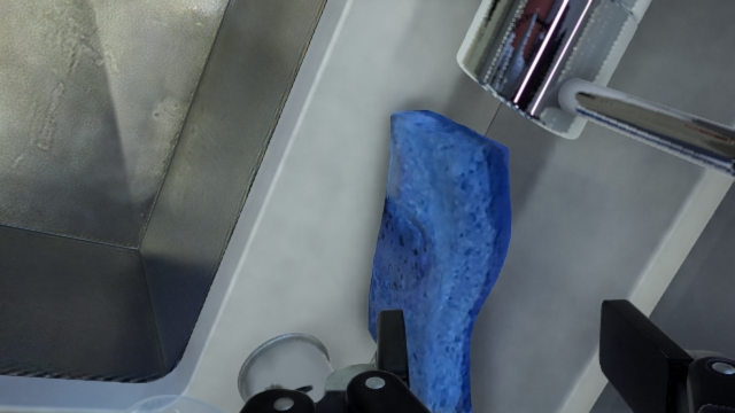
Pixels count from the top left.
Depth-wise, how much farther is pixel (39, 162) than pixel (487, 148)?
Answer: Approx. 156 mm
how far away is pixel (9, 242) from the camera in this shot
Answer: Approx. 336 mm
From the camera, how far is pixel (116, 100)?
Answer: Approx. 354 mm
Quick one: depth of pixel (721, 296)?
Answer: Approx. 183 mm
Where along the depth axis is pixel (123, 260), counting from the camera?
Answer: Approx. 372 mm
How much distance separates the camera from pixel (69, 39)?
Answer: Approx. 331 mm
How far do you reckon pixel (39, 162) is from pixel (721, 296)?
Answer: Approx. 356 mm
